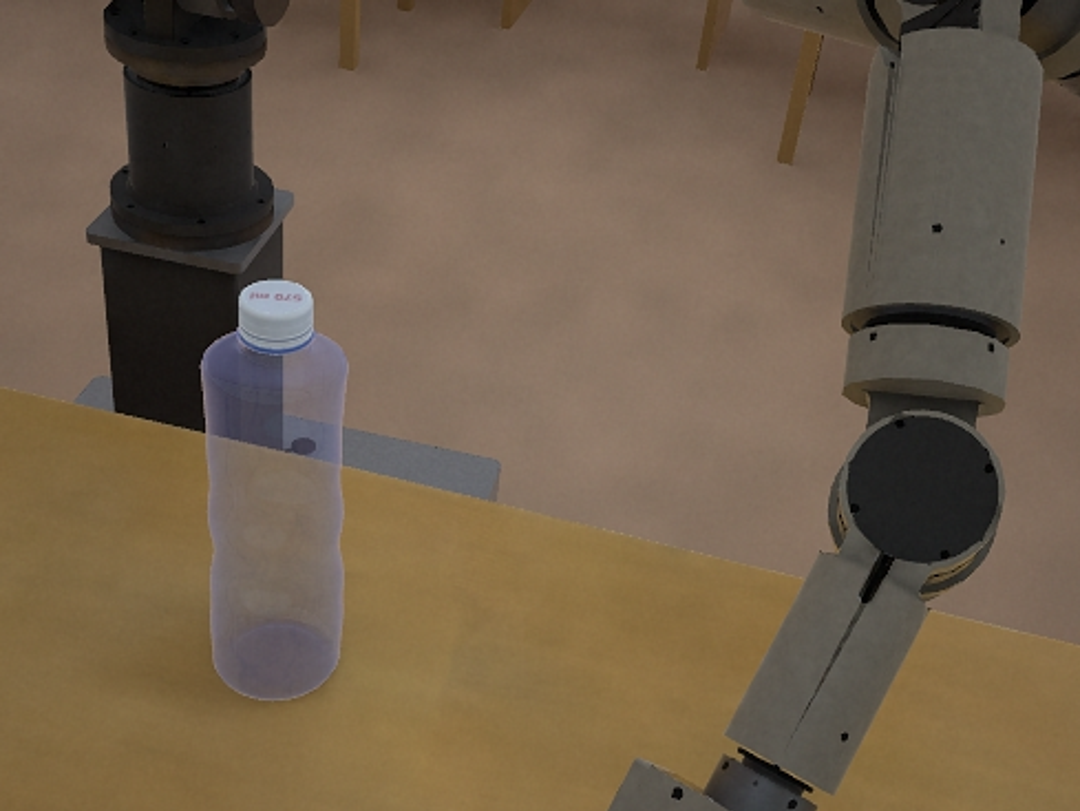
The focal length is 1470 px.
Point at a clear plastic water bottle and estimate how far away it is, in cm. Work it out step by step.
Pixel: (274, 597)
Edge pixels: (208, 513), (344, 515)
Size in the image = sqrt((344 - 208)**2 + (515 - 513)**2) = 136 px
Real size ~ 6.6 cm
Distance = focal length * real size / size in the image = 1470 * 6.6 / 136 = 71.3 cm
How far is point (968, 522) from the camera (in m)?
0.51
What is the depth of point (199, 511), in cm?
89.9
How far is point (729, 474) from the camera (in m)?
2.24
